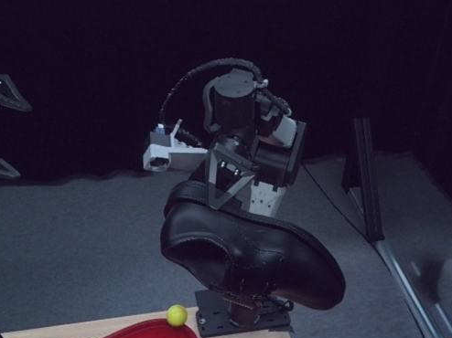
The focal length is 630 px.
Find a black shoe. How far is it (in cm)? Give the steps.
Pixel: (197, 238)
Edges: (233, 297), (269, 216)
Apparent size = sqrt((269 - 233)**2 + (297 - 216)**2) = 89 px
True size ~ 11.7 cm
Depth = focal length * true size / apparent size = 630 * 11.7 / 89 = 82.8 cm
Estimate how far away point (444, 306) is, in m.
2.412
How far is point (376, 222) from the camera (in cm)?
264.5
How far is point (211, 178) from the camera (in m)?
0.827
